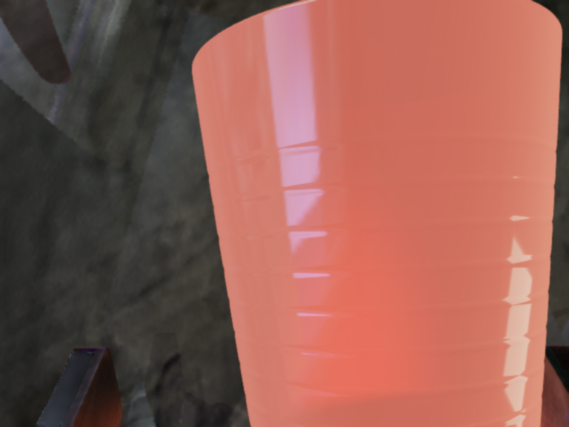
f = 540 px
Tell me the distance from the viewpoint to the point at 75,411. [centimeters]
Its depth is about 9.3cm.
Looking at this photo, what's the depth of the point at 95,365? [centimeters]
The point at 95,365 sits about 10.3cm away.
Give me the range from the camera to the point at 98,387. [centimeters]
Roughly 10.3cm.
